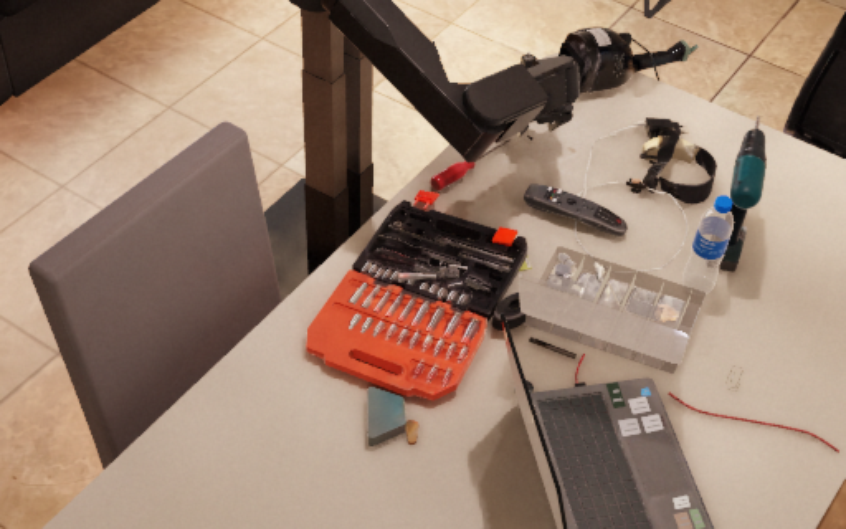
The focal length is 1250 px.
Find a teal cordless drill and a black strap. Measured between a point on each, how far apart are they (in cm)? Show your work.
Teal cordless drill: pixel (749, 177), depth ~ 208.3 cm
Black strap: pixel (658, 146), depth ~ 240.6 cm
Offset across the image ~ 12.3 cm
Depth offset = 240.6 - 208.3 = 32.3 cm
Total distance = sqrt(offset across the image**2 + depth offset**2) = sqrt(12.3**2 + 32.3**2) = 34.6 cm
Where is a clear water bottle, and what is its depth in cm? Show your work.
Position in the image: (704, 280)
Opposite edges: (692, 244), (723, 254)
Span in the image = sqrt((723 - 692)**2 + (254 - 244)**2) = 33 px
Real span ~ 5.4 cm
Distance = focal length * real span / span in the image = 1250 * 5.4 / 33 = 204.5 cm
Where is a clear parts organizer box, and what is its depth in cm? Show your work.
Position in the image: (556, 300)
Opposite edges: (518, 277), (691, 333)
Span in the image = sqrt((691 - 518)**2 + (333 - 277)**2) = 182 px
Real span ~ 27.3 cm
Distance = focal length * real span / span in the image = 1250 * 27.3 / 182 = 187.5 cm
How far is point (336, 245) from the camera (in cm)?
276.7
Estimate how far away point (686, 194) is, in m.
2.33
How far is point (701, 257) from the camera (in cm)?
211.5
